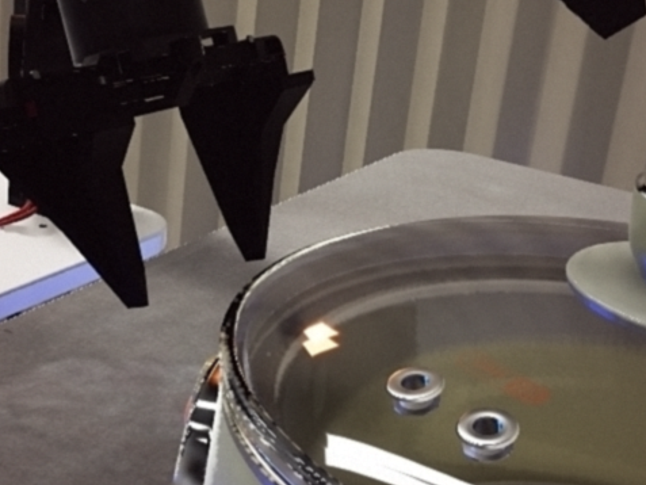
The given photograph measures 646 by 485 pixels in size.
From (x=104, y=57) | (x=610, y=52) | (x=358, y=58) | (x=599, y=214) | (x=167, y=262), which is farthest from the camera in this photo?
(x=358, y=58)

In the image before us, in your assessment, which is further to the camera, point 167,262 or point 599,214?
point 599,214

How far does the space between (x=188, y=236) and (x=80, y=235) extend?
1589 millimetres

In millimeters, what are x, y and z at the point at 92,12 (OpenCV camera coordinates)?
(-89, -88, 475)

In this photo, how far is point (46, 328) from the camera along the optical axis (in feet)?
2.076

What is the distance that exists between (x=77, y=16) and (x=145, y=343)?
0.205 metres

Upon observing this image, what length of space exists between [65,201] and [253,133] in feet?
0.308

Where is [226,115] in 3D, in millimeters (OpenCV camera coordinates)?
(-43, -56, 543)

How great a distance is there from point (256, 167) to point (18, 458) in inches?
6.29

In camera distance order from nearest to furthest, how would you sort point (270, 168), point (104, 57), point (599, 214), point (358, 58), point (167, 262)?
1. point (104, 57)
2. point (270, 168)
3. point (167, 262)
4. point (599, 214)
5. point (358, 58)

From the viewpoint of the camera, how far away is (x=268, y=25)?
1893mm

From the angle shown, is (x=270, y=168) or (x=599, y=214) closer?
(x=270, y=168)

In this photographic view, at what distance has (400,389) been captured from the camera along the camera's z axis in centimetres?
26.0

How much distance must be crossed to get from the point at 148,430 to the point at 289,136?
1.423m

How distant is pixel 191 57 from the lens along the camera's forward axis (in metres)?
0.483

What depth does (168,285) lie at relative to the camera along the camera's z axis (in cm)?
70.7

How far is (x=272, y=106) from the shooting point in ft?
1.731

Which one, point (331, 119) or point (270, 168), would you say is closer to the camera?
point (270, 168)

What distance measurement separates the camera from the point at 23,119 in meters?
0.442

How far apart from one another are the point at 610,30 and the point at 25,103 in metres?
0.249

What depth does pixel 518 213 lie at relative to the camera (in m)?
0.918

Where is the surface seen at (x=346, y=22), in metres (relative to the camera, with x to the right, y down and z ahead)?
(0.034, -0.329, 1.843)

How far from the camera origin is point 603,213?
94.4cm
